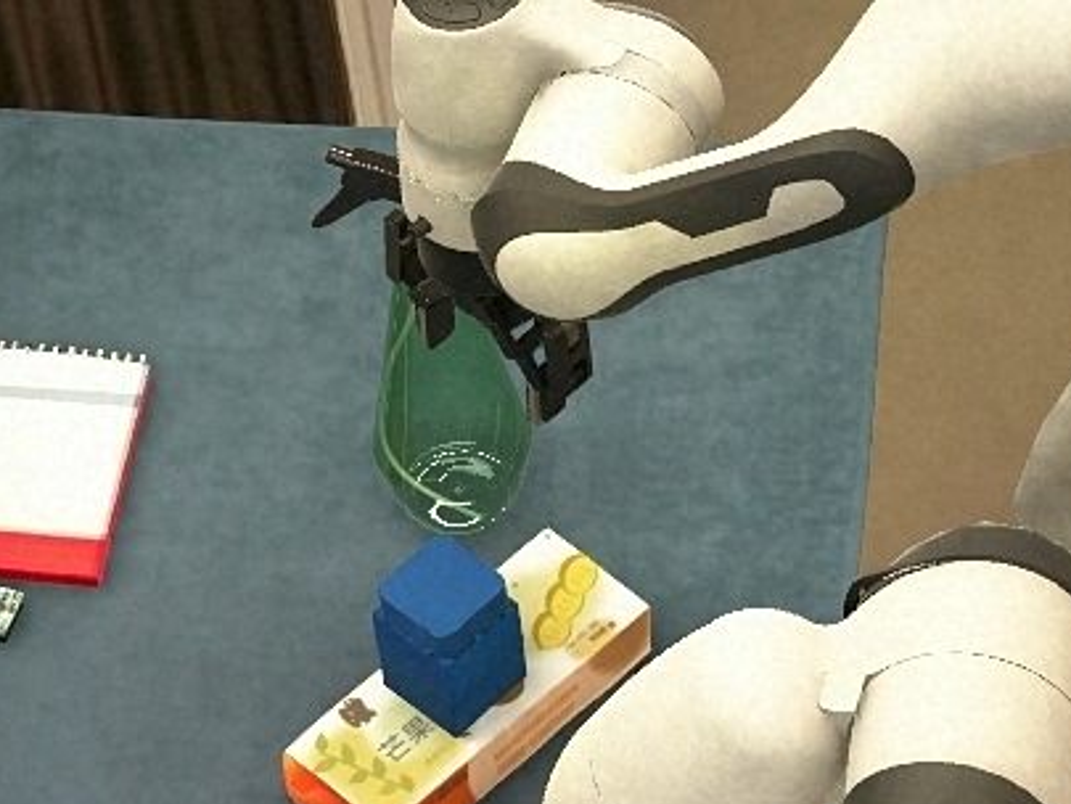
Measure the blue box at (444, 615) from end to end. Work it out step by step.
Real size ≈ 8.5 cm
Edges: (399, 565), (490, 668)
Apparent size = √((490 − 399)² + (668 − 565)²) = 137 px
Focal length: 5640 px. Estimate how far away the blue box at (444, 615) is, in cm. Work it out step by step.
Distance from the camera = focal length × real size ÷ apparent size = 5640 × 8.5 ÷ 137 = 349.9 cm
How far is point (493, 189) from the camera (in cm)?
298.4
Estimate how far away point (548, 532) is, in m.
3.52
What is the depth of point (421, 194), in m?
3.11
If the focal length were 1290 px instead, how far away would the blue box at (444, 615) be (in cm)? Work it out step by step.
Distance from the camera = focal length × real size ÷ apparent size = 1290 × 8.5 ÷ 137 = 80.0 cm
